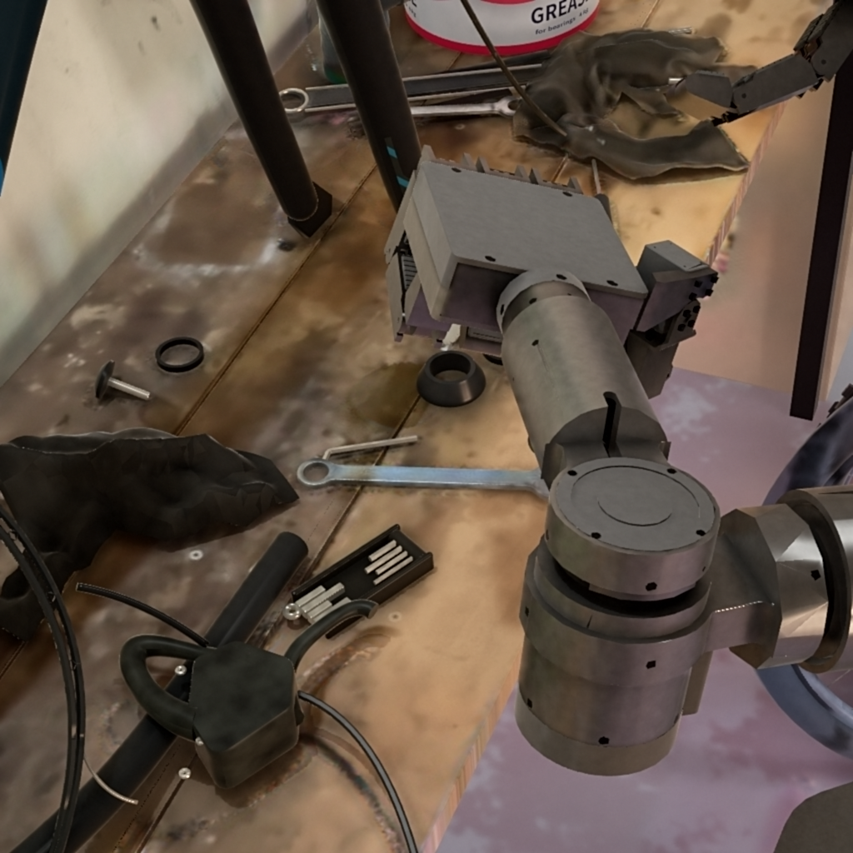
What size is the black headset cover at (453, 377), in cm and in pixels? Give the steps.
True size ≈ 4.4 cm
Opposite edges: (429, 402), (472, 359)
Apparent size = sqrt((472 - 429)^2 + (402 - 359)^2) = 61 px
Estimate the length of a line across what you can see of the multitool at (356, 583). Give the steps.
True size ≈ 8.5 cm
Opposite edges: (305, 617), (418, 545)
Apparent size = sqrt((418 - 305)^2 + (617 - 545)^2) = 134 px
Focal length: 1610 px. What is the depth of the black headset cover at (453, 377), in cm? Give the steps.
Distance from the camera = focal length * true size / apparent size = 1610 * 4.4 / 61 = 116.1 cm
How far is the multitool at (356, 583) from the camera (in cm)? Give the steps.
Distance from the camera = focal length * true size / apparent size = 1610 * 8.5 / 134 = 102.1 cm
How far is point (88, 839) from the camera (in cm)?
83.3
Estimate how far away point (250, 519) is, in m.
1.03
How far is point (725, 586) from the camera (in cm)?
61.1
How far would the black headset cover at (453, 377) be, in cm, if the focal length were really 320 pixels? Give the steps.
Distance from the camera = focal length * true size / apparent size = 320 * 4.4 / 61 = 23.1 cm
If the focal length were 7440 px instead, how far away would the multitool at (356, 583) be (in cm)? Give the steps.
Distance from the camera = focal length * true size / apparent size = 7440 * 8.5 / 134 = 471.9 cm
